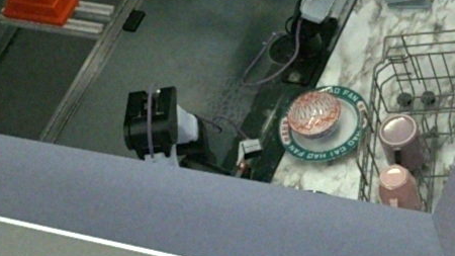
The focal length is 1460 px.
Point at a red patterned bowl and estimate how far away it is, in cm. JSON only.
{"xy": [311, 108], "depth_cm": 321.5}
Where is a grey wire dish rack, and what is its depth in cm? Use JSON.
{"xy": [433, 133], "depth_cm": 307.7}
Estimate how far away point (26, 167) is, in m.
2.183
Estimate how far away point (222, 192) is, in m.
2.031
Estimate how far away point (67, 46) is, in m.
4.683
